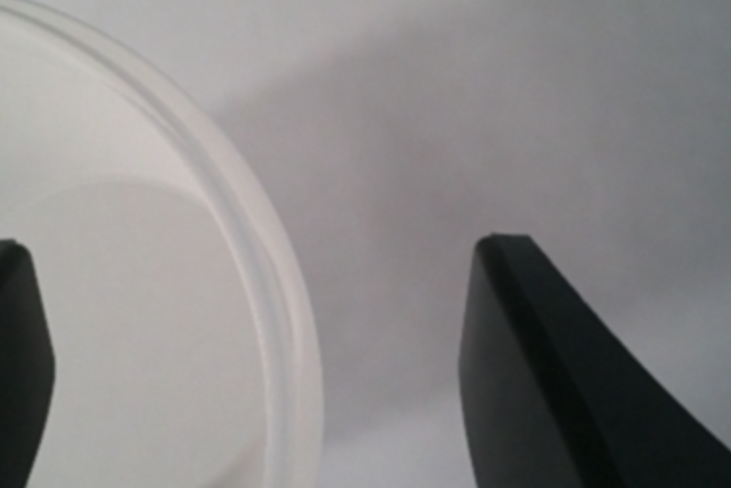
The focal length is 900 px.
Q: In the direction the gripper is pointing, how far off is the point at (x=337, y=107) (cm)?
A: 13.2 cm.
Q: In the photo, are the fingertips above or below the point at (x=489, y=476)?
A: Above.
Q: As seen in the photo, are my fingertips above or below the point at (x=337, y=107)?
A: Below.
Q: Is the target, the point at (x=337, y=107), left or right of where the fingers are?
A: Right.
